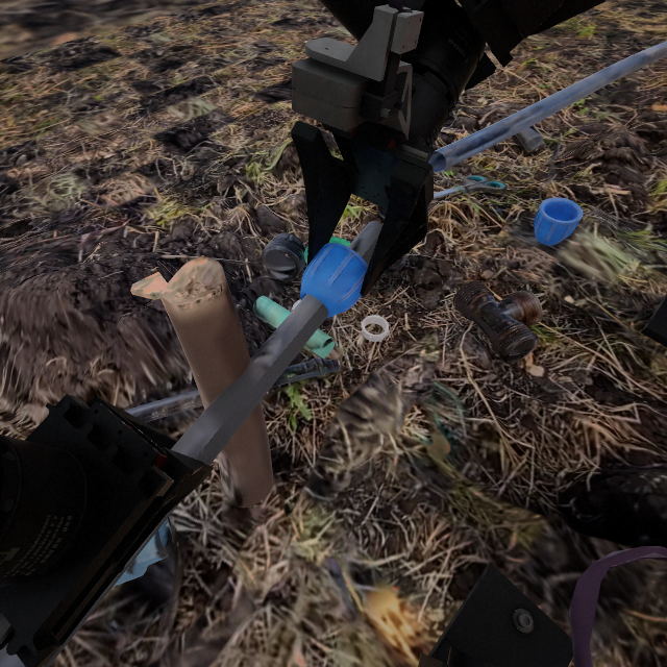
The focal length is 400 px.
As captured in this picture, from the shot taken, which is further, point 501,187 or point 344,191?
point 501,187

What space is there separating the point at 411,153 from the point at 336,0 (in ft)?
0.374

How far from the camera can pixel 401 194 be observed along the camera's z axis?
0.266 m

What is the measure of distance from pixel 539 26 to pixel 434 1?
7.8cm

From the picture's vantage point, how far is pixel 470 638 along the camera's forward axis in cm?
29.2

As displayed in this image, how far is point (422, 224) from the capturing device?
322 mm

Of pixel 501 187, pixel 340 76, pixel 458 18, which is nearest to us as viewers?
pixel 340 76

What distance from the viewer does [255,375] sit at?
0.966 feet

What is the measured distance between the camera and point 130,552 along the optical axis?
0.723 ft

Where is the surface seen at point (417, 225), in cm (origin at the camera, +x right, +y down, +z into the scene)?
(6.8, -8.8, 32.2)

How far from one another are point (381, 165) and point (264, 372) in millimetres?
171

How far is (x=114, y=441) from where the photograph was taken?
0.204 meters

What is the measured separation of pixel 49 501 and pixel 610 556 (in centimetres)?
27.6

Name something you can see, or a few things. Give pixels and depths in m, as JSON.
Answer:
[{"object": "black threaded adaptor", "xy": [297, 248], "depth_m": 0.521}, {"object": "blue compression nut", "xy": [325, 283], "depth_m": 0.322}, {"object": "grey pipe", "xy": [227, 405], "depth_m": 0.283}, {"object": "dark tee fitting", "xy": [502, 315], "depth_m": 0.449}]

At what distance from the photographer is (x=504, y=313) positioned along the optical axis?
17.80 inches

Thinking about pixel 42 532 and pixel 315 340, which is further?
pixel 315 340

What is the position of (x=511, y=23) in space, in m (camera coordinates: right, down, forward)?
(0.113, -0.197, 0.251)

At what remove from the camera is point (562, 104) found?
21.19 inches
